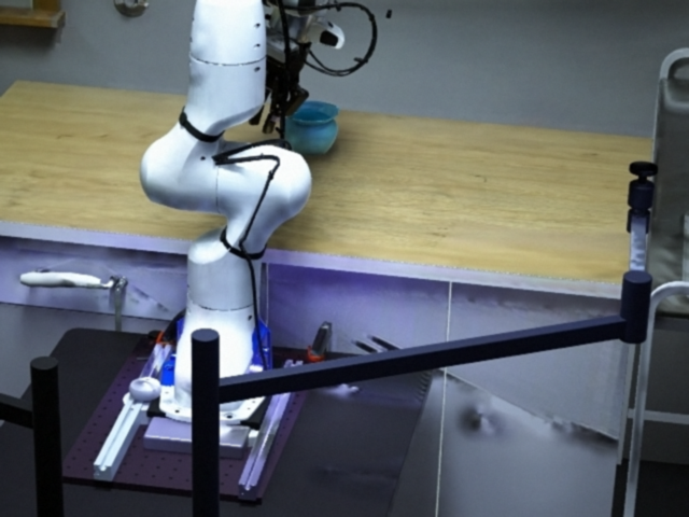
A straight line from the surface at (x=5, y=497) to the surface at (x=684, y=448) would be 2.02 meters long.
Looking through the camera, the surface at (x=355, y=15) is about 4.14 meters away.
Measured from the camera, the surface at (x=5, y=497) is 2.87 meters away.
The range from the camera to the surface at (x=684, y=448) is 4.46 meters.
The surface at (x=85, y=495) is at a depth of 2.88 meters.
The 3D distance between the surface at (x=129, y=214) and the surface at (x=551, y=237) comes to 0.71 meters.
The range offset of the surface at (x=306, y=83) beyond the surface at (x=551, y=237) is 0.87 meters.
